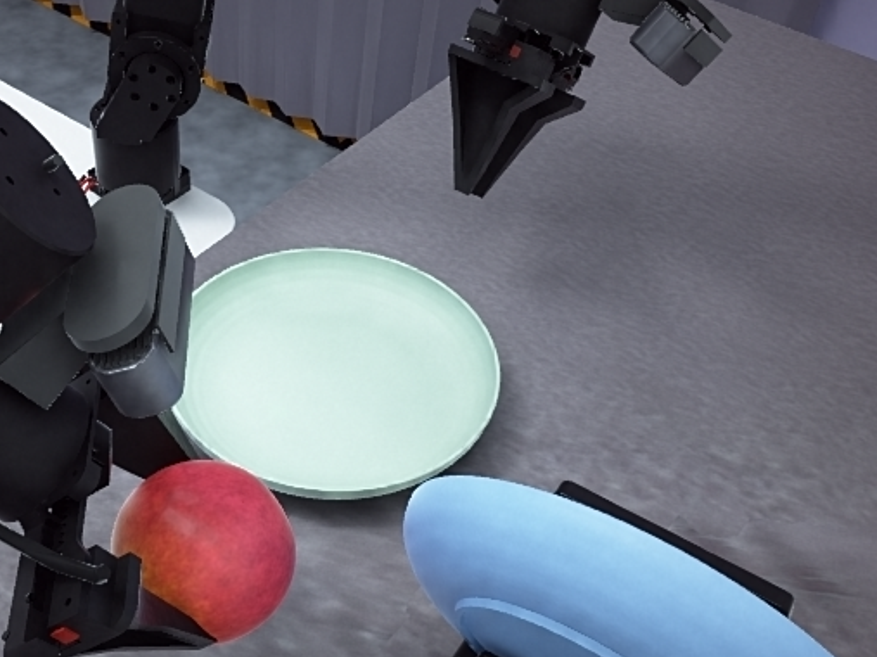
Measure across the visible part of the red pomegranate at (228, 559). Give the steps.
True size ≈ 7.5 cm
Endpoints: (147, 478), (276, 608)
Size in the image = √((276 − 147)² + (608 − 478)²) = 183 px
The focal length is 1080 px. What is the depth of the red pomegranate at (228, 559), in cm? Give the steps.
Distance from the camera = focal length × true size ÷ size in the image = 1080 × 7.5 ÷ 183 = 44.3 cm
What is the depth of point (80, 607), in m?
0.36
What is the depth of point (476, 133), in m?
0.65
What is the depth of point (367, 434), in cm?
63.5
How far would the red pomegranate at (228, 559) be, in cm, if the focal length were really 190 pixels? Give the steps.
Distance from the camera = focal length × true size ÷ size in the image = 190 × 7.5 ÷ 183 = 7.8 cm
